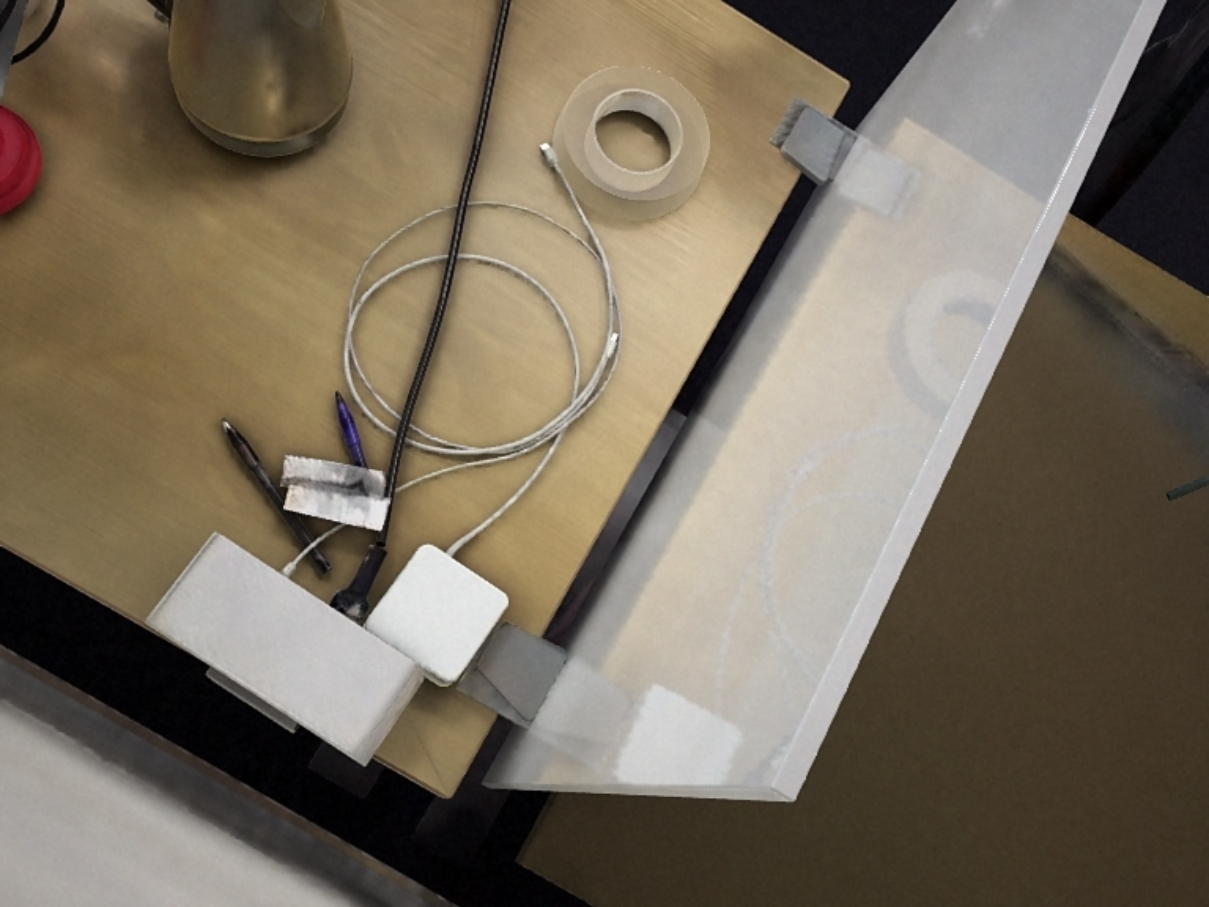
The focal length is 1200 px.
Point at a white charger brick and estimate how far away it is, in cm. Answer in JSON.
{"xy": [411, 613], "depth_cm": 87.2}
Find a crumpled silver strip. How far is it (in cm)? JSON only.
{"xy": [345, 503], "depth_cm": 89.3}
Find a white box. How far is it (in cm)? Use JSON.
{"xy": [202, 610], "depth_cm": 81.9}
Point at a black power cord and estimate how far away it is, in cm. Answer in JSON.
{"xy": [422, 362], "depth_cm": 94.4}
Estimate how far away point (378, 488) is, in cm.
90.7
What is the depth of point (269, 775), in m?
1.62
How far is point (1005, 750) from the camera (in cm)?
98.3
